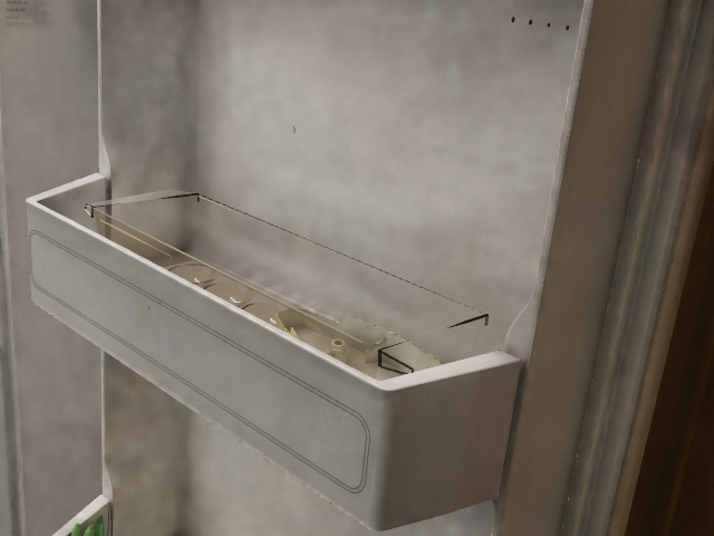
**Need depth of the surface at (108, 260) from the camera. Tell me briefly.**
Estimated at 60.8 cm.

**Give me the depth of the surface at (562, 286). Tell me briefly.**
47.6 cm, roughly.

**Tell me the distance between the surface at (639, 424) and the surface at (336, 370). Answer in a sentence.**
I'd say 21.5 cm.

**What's the camera depth reading for the surface at (490, 424)? Tell me briefly.**
Close to 48.2 cm.

**Work out how far the surface at (639, 424) is from the camera's viewpoint. Answer in a sentence.**
It's roughly 54.8 cm from the lens.

**For this image, determine the depth of the surface at (543, 262). Tell me briefly.**
Depth: 45.9 cm.

**How far is it from the surface at (543, 262) over to the surface at (108, 260)? Tell me briefly.**
approx 31.3 cm

**Would you say the surface at (194, 17) lies more than 110 cm from where the camera is?**
no

